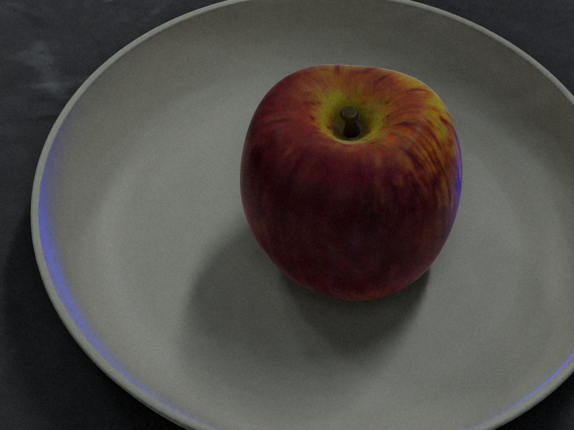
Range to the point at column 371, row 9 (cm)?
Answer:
49.6cm
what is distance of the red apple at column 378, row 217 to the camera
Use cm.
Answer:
39.0cm
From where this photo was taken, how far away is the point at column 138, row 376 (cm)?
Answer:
40.9cm
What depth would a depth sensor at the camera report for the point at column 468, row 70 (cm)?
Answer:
49.1cm
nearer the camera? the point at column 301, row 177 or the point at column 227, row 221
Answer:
the point at column 301, row 177
